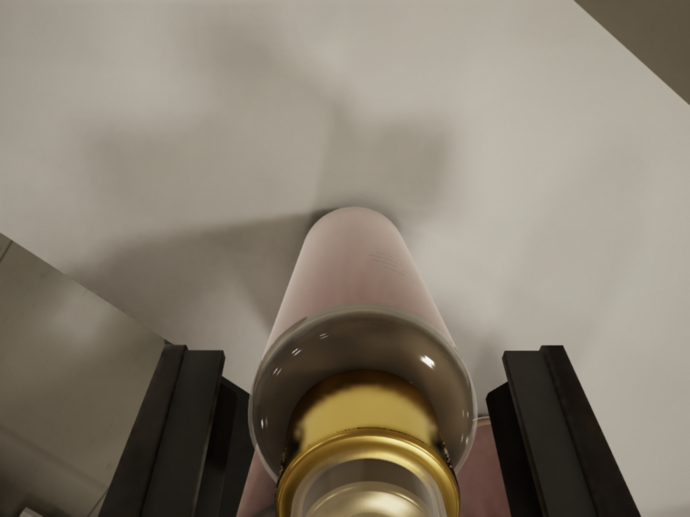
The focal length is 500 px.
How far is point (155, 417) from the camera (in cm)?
8.9
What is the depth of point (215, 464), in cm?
9.9
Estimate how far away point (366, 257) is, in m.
0.121
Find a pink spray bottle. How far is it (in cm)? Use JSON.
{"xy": [404, 370], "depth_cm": 8.4}
